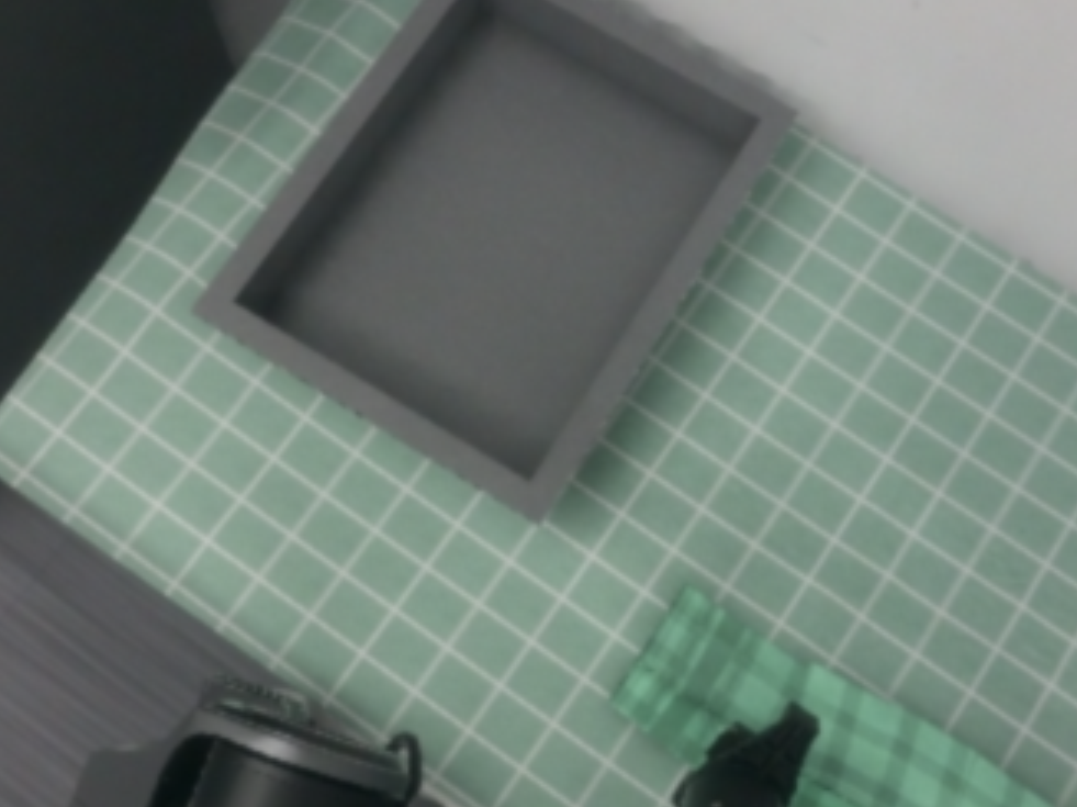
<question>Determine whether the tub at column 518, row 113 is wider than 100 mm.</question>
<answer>Yes.</answer>
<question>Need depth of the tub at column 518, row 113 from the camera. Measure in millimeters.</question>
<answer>853 mm.</answer>
